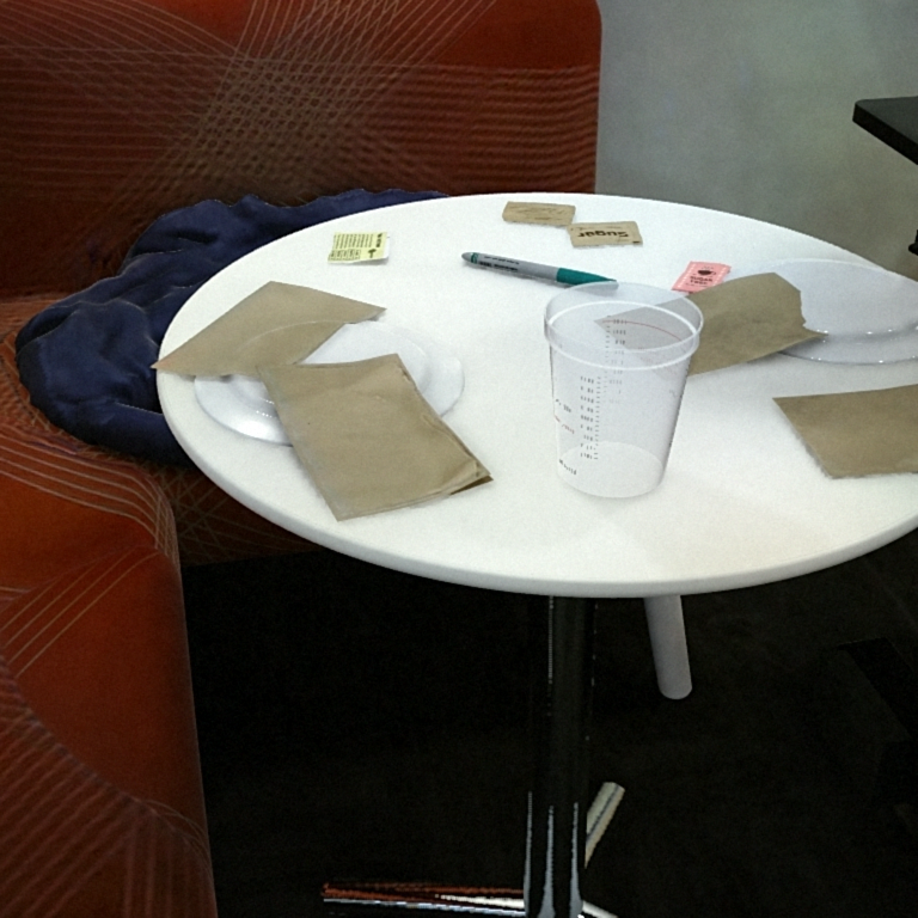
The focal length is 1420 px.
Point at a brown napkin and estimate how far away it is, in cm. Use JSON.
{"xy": [264, 331], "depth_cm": 104.7}
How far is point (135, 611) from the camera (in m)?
1.220
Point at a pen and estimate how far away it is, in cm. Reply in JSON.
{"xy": [505, 261], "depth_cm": 115.6}
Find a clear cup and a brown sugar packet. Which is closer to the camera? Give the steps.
Clear cup: pixel (635, 337), depth ~ 89.5 cm
Brown sugar packet: pixel (538, 212), depth ~ 126.3 cm
Compare the depths: 89.5 < 126.3
Answer: clear cup
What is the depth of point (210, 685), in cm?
182.1
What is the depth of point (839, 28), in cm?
204.8
